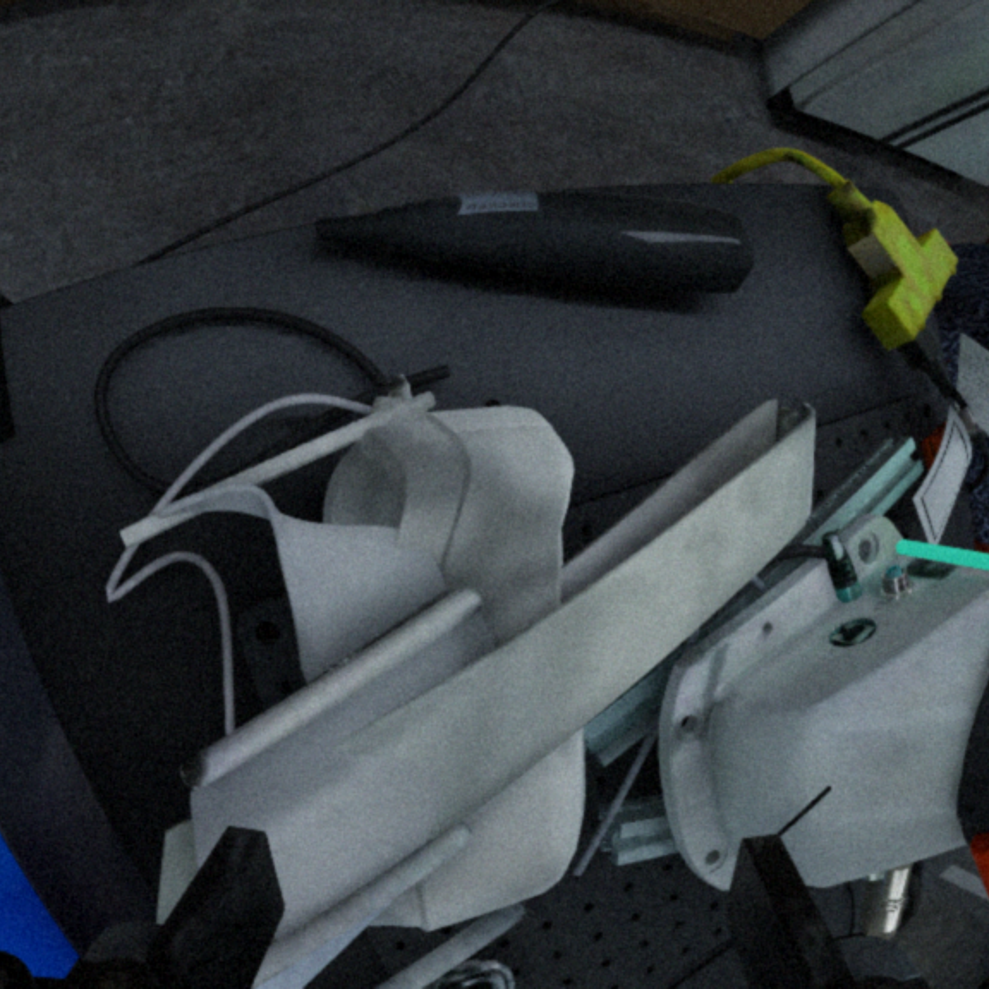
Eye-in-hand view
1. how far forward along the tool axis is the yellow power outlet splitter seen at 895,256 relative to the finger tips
11.0 inches
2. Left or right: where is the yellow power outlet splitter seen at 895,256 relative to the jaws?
right
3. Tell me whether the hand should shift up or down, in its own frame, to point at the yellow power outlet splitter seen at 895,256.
up
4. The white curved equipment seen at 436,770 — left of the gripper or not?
yes
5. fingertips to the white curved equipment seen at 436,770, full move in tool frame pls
left: 0.8 inches, down: 0.9 inches, forward: 2.3 inches
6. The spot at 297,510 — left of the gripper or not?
yes
